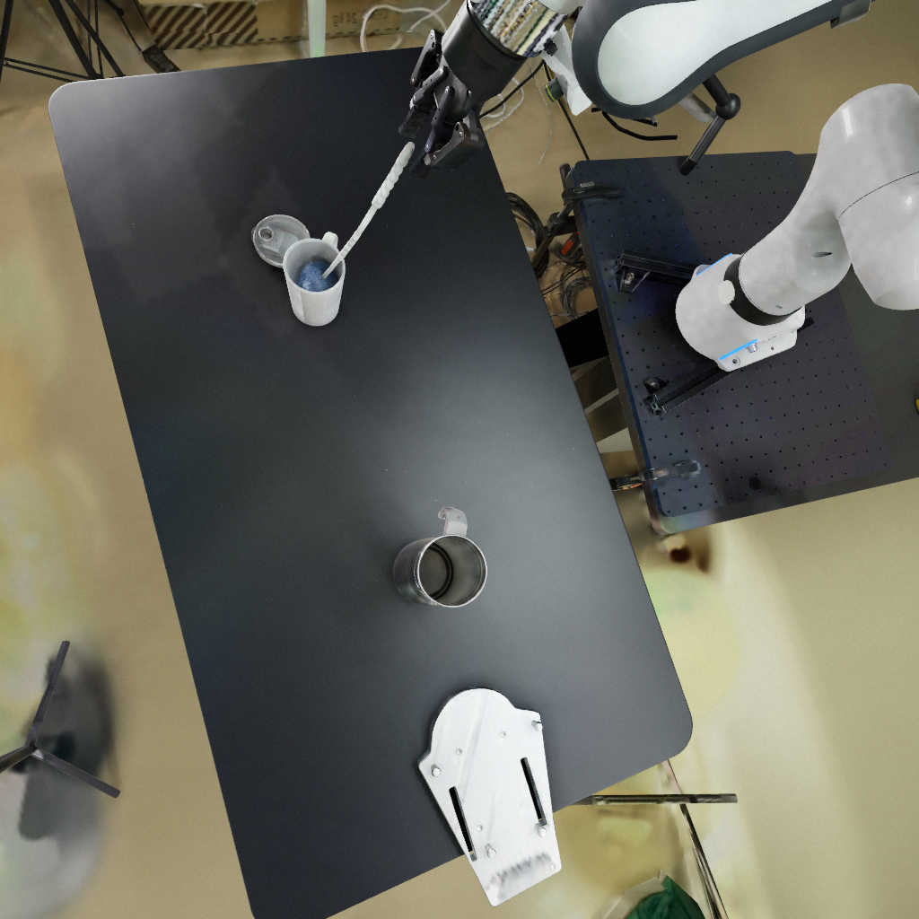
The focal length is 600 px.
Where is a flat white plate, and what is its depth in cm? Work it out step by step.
Position in the image: (483, 732)
Endpoints: (454, 692), (550, 876)
Span in pixels = sqrt((550 - 454)^2 + (876 - 692)^2) = 208 px
Real span ≈ 28.6 cm
Depth = focal length * real span / span in pixels = 600 * 28.6 / 208 = 82.5 cm
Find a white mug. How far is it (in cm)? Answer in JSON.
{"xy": [319, 305], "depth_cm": 87.0}
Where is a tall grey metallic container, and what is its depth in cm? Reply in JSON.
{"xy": [457, 558], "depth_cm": 85.5}
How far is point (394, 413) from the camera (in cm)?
94.9
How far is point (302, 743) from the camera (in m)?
0.832
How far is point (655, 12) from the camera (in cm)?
41.6
